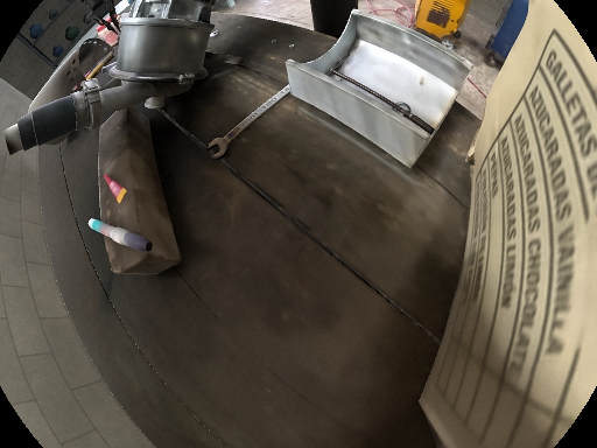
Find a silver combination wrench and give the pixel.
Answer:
[233, 133]

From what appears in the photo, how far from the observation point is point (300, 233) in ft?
0.865

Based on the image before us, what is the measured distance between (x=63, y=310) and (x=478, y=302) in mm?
1598

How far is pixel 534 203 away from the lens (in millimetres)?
83

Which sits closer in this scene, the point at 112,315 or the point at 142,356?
the point at 142,356

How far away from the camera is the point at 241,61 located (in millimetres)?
331

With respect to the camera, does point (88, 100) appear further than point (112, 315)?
No

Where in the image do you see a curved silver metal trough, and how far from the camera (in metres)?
(394,65), 0.270 metres

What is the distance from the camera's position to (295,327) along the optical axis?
24.2cm

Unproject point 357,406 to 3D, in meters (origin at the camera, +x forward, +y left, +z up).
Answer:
(0.209, -0.069, -0.213)

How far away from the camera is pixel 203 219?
11.24 inches

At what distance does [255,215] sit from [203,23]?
0.969 feet

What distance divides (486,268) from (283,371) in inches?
9.09

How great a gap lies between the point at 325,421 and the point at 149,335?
26.4cm

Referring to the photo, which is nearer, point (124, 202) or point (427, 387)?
point (427, 387)

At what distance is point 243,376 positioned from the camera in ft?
0.773

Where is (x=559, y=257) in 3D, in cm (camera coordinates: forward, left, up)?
(5.8, -12.0, -1.5)

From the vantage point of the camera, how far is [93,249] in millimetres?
312

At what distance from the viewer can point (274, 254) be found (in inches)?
10.35
